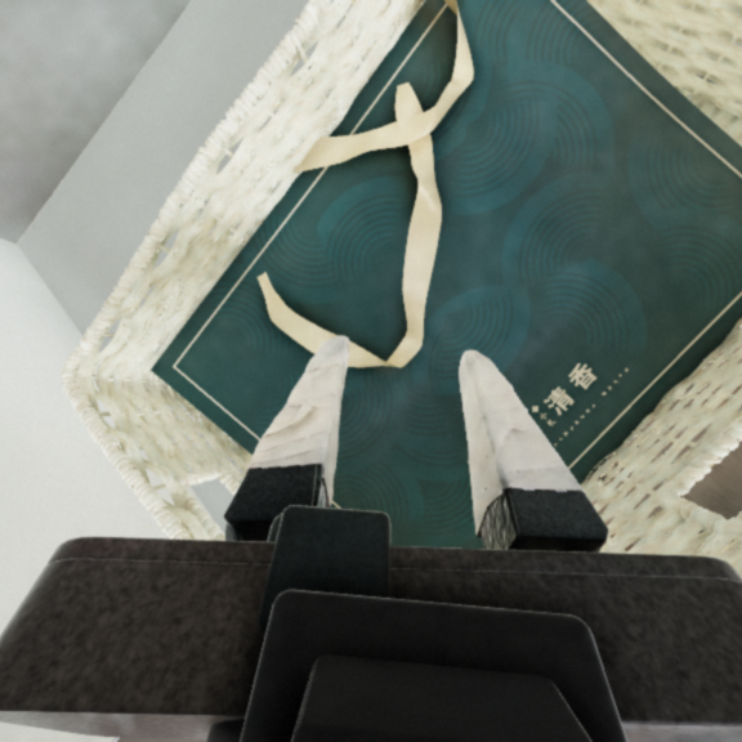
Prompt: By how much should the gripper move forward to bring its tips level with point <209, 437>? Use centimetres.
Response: 3.5 cm

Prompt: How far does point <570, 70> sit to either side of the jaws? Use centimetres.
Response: right 8.3 cm

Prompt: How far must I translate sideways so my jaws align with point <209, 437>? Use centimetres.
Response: left 11.7 cm

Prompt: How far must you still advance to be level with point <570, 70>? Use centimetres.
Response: 15.9 cm

